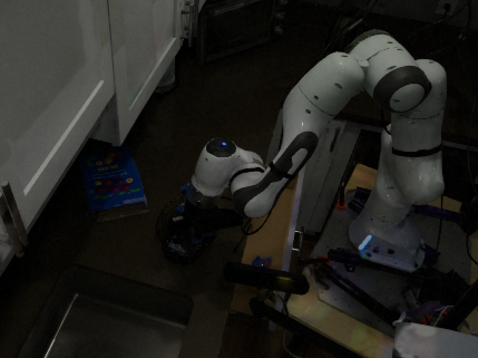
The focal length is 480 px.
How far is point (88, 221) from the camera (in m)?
1.50
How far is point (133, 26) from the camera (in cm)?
100.9
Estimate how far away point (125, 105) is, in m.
1.06
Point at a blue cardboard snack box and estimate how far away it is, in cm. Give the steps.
Pixel: (117, 191)
Edges: (85, 191), (140, 177)
Size in pixels = sqrt((140 - 85)^2 + (191 - 177)^2) = 57 px
Physical size: about 17.7 cm
Distance from the camera = focal length * physical size / size in pixels = 480 * 17.7 / 57 = 149.1 cm
